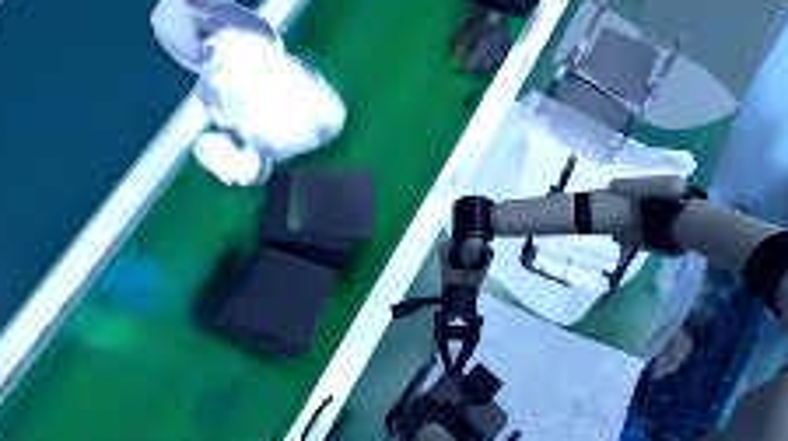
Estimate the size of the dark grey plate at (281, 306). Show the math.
Physical span: about 14.2 cm
Opposite edges: (272, 335), (298, 256)
Apparent span = sqrt((298 - 272)^2 + (335 - 256)^2) = 83 px
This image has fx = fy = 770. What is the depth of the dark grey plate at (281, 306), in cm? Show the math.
Depth = focal length * physical span / apparent span = 770 * 14.2 / 83 = 131.7 cm
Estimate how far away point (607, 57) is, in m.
1.538
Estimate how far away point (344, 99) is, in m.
1.447
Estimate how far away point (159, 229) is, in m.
1.304
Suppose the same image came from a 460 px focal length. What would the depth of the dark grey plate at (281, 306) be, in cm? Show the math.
Depth = focal length * physical span / apparent span = 460 * 14.2 / 83 = 78.7 cm
